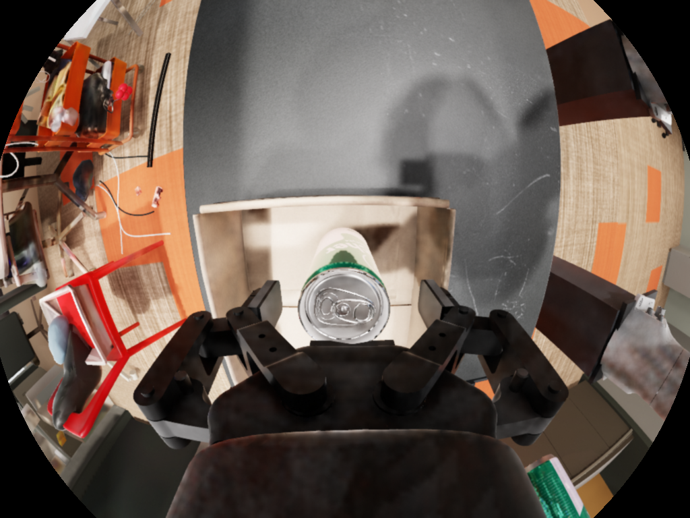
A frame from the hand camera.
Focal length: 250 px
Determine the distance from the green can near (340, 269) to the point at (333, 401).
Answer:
7.5 cm.
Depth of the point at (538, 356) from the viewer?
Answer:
6.5 cm.
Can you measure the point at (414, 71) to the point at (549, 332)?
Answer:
55.5 cm.
